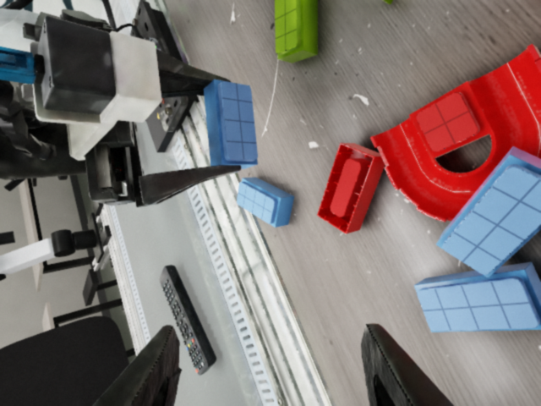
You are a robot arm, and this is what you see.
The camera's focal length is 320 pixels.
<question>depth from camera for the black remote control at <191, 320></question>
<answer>Roughly 18.8 inches.</answer>
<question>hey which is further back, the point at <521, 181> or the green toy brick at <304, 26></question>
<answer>The green toy brick at <304, 26>.</answer>
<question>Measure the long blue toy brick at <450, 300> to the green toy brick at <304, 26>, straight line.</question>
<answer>Roughly 9.2 inches.</answer>
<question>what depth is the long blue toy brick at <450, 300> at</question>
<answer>Roughly 7.6 inches.</answer>
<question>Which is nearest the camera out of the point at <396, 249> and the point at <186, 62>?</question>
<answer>The point at <396, 249>.</answer>
